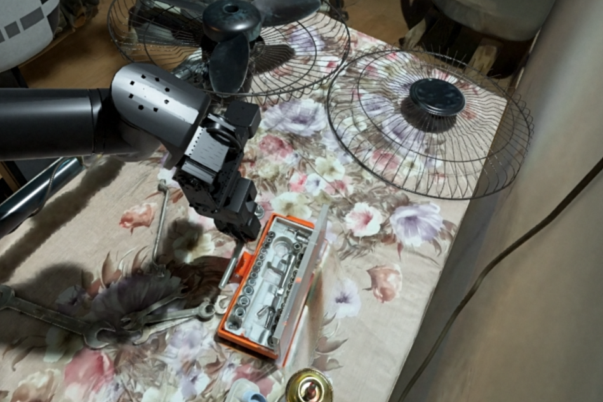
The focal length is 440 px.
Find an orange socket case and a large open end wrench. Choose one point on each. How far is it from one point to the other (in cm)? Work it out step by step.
Orange socket case: at (237, 332), depth ≈ 71.7 cm
Large open end wrench: at (48, 315), depth ≈ 72.9 cm
Difference in the image plane ≈ 31.2 cm
Depth difference = 72.9 − 71.7 = 1.2 cm
Straight-line distance = √(difference in the image plane² + depth difference²) = √(31.2² + 1.2²) = 31.2 cm
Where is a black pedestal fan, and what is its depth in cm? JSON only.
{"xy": [234, 27], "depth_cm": 90.7}
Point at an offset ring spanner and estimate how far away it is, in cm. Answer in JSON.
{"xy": [163, 182], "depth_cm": 89.6}
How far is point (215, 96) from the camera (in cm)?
103.9
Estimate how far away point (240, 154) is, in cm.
62.0
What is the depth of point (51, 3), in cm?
79.2
